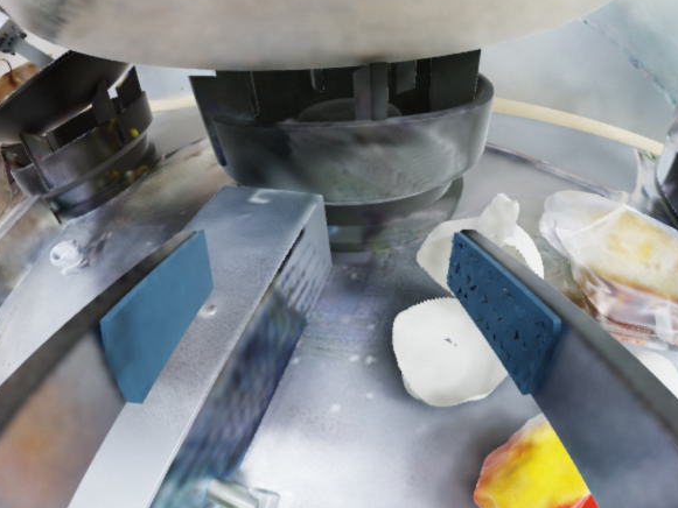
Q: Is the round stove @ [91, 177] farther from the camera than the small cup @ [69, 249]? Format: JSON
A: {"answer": true}
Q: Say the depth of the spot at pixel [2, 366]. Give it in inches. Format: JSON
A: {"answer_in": 7.6}
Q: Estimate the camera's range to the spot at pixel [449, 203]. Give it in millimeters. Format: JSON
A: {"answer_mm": 298}
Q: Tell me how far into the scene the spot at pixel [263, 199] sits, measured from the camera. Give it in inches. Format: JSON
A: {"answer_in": 8.6}
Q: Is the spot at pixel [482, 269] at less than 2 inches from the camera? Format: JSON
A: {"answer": false}
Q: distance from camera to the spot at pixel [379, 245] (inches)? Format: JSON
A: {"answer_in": 10.8}
